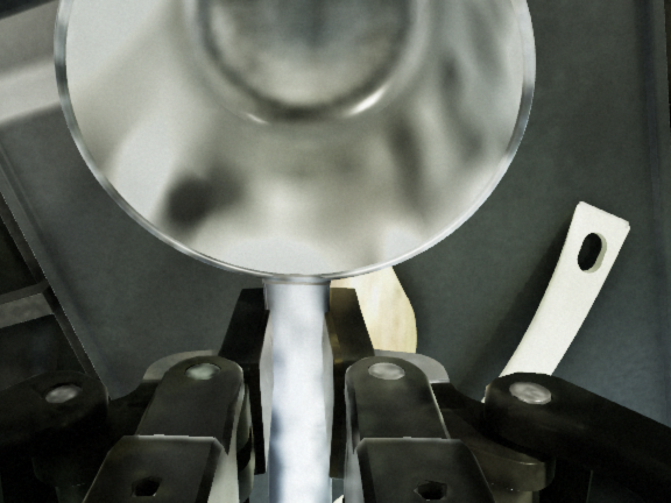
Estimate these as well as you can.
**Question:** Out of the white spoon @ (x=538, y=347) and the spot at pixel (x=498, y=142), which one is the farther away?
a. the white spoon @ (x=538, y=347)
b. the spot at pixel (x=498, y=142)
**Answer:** a

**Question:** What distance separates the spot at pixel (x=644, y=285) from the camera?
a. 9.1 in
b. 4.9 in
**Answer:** a

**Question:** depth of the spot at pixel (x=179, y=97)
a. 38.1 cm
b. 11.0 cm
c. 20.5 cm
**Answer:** b

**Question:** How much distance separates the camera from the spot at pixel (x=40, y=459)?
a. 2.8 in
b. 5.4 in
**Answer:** a

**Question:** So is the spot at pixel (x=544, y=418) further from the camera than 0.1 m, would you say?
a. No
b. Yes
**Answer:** a

